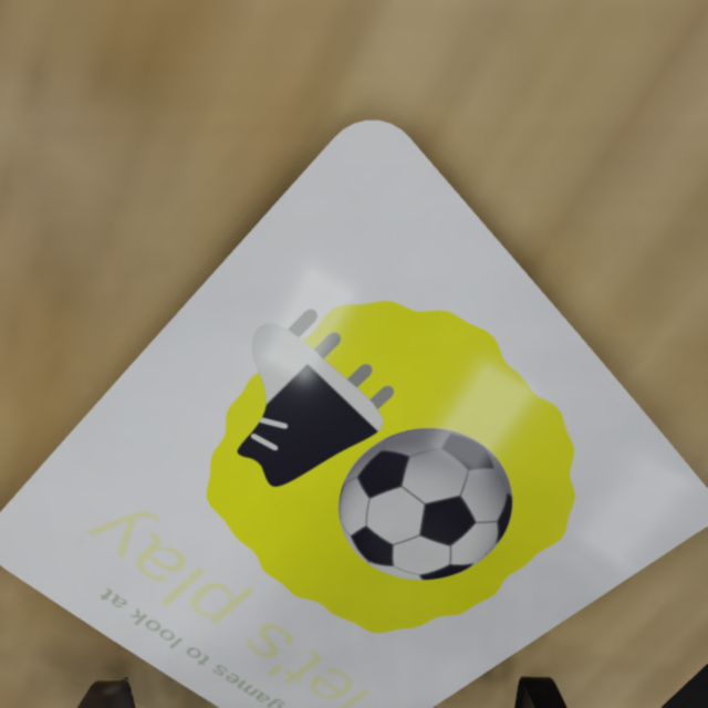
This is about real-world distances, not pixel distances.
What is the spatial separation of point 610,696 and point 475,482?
0.287 ft

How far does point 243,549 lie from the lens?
0.200 ft

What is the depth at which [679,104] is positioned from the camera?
0.057 meters

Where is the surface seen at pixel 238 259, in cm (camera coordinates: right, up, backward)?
(-1.7, 1.4, -5.0)

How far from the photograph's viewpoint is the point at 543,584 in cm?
6.3

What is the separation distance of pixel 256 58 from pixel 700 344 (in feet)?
0.316

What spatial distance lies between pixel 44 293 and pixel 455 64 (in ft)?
0.273

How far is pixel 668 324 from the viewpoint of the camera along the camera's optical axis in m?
0.066

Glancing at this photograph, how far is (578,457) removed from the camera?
57 millimetres

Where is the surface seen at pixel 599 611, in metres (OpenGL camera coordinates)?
(0.059, -0.062, -0.082)

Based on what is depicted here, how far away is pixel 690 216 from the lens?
61 millimetres

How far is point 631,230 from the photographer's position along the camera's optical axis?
0.062m

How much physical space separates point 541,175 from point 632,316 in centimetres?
3.2

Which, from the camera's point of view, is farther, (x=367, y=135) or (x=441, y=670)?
(x=441, y=670)

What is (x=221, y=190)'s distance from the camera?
60mm
